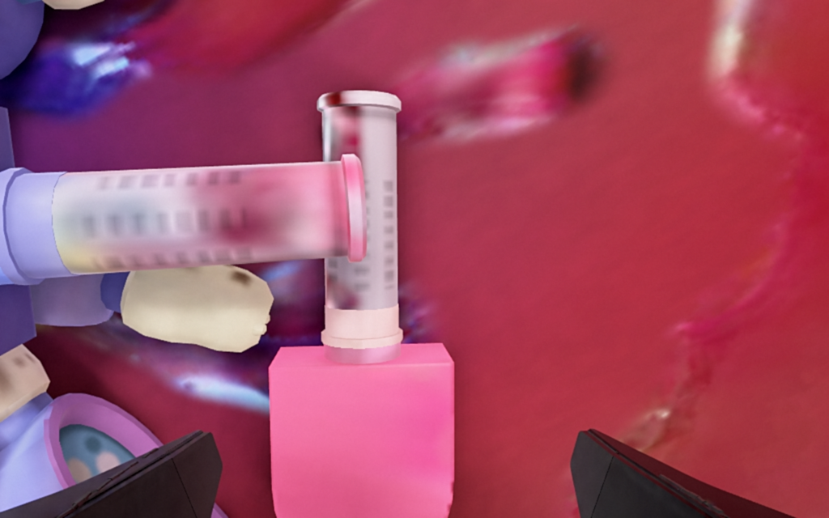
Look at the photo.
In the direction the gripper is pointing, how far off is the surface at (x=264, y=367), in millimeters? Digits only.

58

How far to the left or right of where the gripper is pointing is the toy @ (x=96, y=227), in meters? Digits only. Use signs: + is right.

-0.056

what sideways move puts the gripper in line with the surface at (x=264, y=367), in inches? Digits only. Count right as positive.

-1.7

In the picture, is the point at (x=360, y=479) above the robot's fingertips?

no

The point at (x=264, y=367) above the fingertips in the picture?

yes

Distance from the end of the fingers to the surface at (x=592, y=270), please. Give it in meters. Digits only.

0.105

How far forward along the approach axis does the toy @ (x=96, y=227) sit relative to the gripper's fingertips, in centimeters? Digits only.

2.3

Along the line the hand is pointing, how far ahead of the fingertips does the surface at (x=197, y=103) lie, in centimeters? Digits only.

10.0

